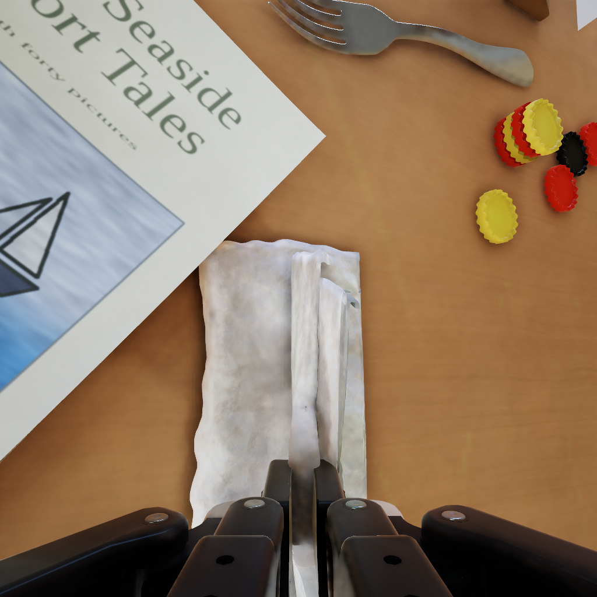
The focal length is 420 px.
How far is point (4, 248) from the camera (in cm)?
10.1
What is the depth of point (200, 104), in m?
0.129
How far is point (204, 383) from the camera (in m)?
0.154
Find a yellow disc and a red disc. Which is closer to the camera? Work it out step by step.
Yellow disc: at (492, 203), depth ≈ 25.1 cm
Red disc: at (558, 190), depth ≈ 28.9 cm
Depths: 25.1 < 28.9
Closer: yellow disc
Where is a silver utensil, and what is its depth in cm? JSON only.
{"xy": [356, 27], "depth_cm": 20.9}
